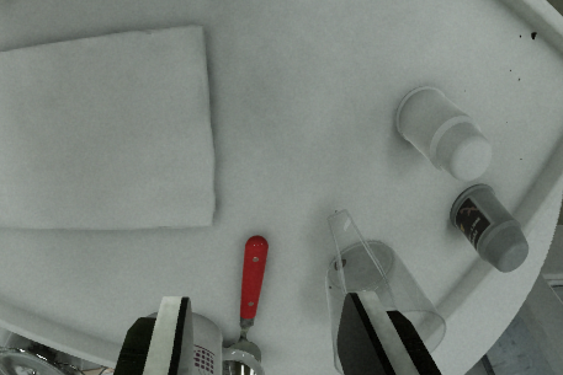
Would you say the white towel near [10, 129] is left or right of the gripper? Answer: left
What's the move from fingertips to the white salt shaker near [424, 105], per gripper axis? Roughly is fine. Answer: right by 11 centimetres, up by 4 centimetres, forward by 14 centimetres
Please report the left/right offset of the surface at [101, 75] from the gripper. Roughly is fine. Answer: left by 9 centimetres
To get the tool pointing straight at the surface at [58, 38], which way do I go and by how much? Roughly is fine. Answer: left by 12 centimetres, up by 8 centimetres
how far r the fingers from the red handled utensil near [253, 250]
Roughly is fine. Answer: about 19 centimetres
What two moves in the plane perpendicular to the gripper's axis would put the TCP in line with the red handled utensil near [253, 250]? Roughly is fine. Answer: right by 1 centimetre, down by 8 centimetres
